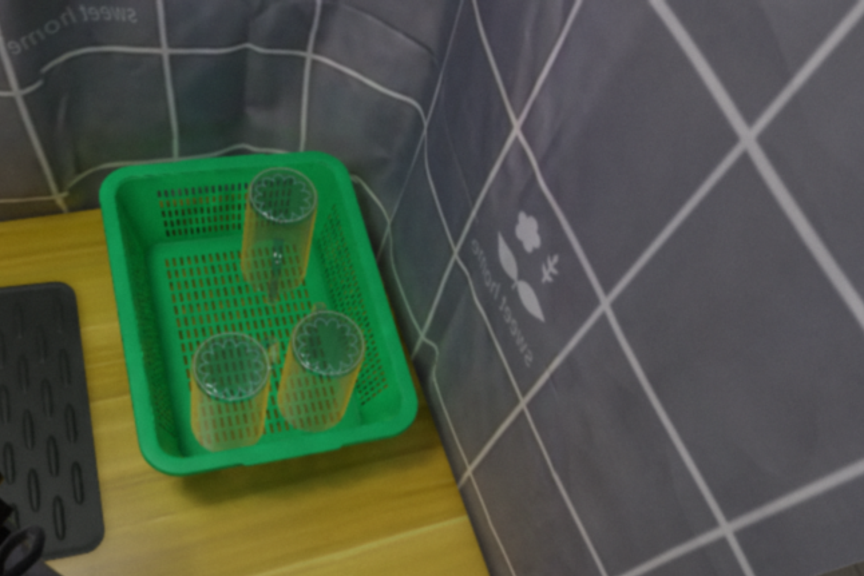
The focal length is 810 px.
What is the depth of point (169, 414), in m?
0.820
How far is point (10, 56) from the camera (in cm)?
69.7
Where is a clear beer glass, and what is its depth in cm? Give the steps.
Position in the image: (274, 246)
Endpoints: (269, 304), (286, 167)
Apparent span = √((286 − 269)² + (304 − 167)²) = 138 px
True span ≈ 14.4 cm
Distance = focal length × true span / apparent span = 810 × 14.4 / 138 = 84.5 cm
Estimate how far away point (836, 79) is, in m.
0.346
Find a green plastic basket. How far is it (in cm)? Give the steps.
Position in the image: (119, 191)
Endpoints: (119, 327), (382, 285)
Apparent span = √((382 − 119)² + (327 − 285)²) = 266 px
True span ≈ 26.5 cm
Distance = focal length × true span / apparent span = 810 × 26.5 / 266 = 80.7 cm
